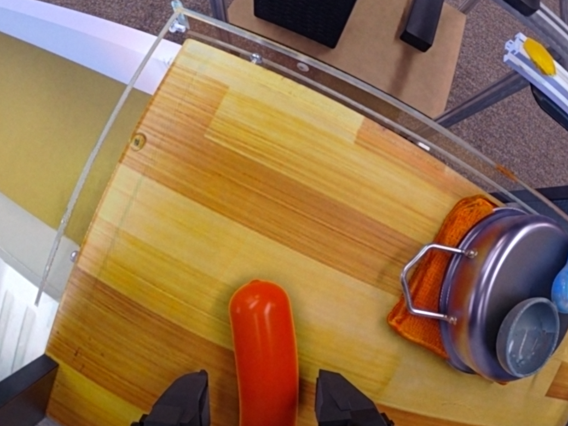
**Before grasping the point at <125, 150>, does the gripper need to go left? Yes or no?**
Yes.

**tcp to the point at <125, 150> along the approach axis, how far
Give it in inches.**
The point at <125, 150>: 0.5 inches.

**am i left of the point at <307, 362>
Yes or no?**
Yes.

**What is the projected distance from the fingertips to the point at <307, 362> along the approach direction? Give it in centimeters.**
Roughly 1.4 centimeters ahead of the tips.

